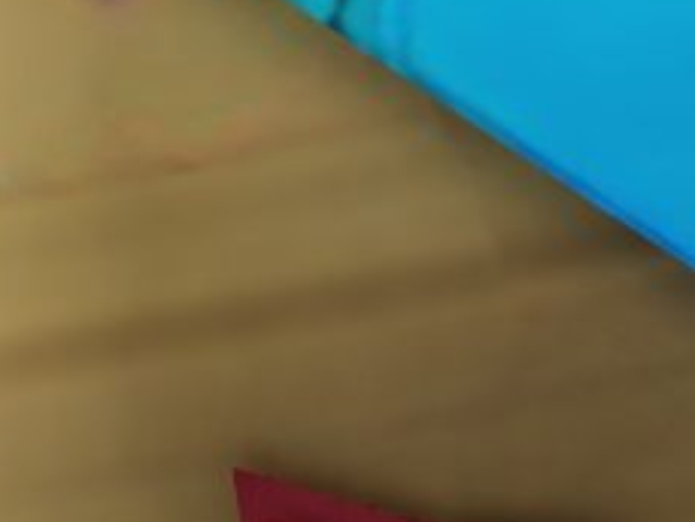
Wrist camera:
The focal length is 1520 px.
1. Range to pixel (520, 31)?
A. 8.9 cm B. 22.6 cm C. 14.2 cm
C.
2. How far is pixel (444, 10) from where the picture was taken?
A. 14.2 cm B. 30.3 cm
A.
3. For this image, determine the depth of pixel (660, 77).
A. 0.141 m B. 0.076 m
A.
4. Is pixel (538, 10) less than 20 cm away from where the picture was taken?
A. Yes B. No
A.
